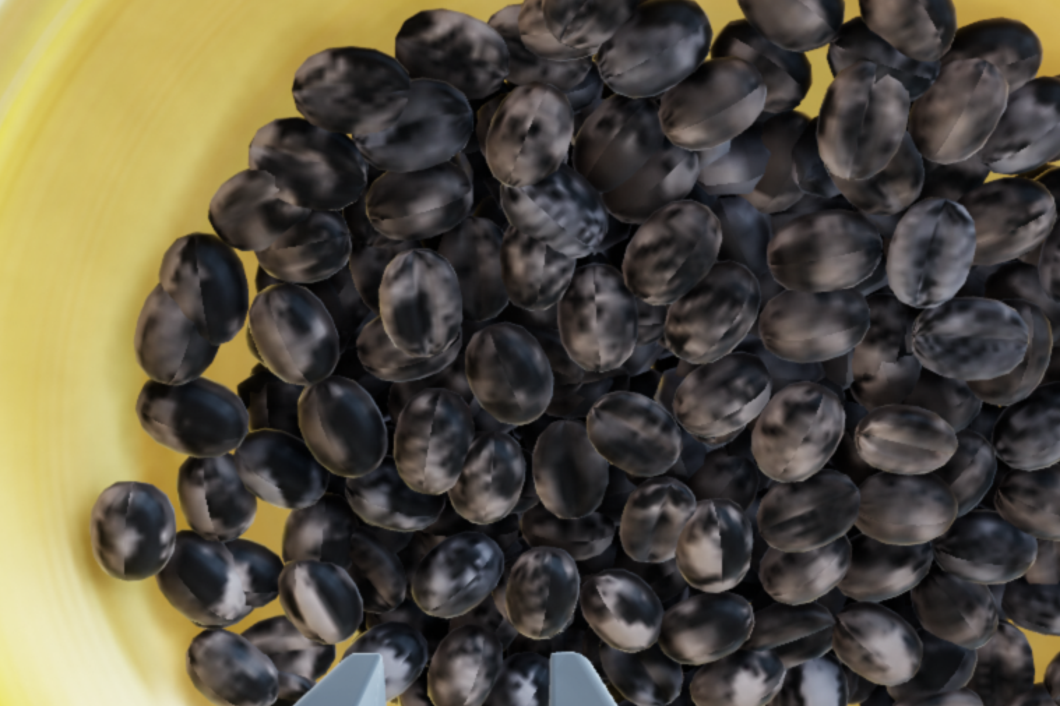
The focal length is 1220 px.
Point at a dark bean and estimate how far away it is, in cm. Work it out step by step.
Pixel: (461, 567)
Opposite edges: (421, 610), (492, 540)
Size in pixels = sqrt((492 - 421)^2 + (610 - 540)^2) = 100 px
Physical size ≈ 1.1 cm
Distance from the camera = focal length * physical size / size in pixels = 1220 * 1.1 / 100 = 13.4 cm
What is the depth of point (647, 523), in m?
0.13
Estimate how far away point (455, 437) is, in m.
0.12
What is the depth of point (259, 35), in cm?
10.9
